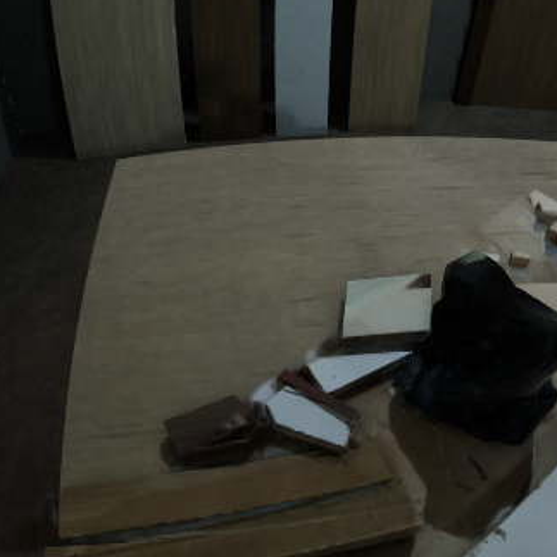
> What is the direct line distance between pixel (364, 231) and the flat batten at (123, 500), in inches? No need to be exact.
It comes to 19 inches.
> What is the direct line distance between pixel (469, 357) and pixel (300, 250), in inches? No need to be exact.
It comes to 12 inches.
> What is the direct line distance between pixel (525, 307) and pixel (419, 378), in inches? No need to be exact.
It comes to 5 inches.
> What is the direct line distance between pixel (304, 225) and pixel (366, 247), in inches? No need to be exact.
It comes to 4 inches.
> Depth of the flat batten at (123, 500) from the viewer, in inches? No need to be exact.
It's 19 inches away.
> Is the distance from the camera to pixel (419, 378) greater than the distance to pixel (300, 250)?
no
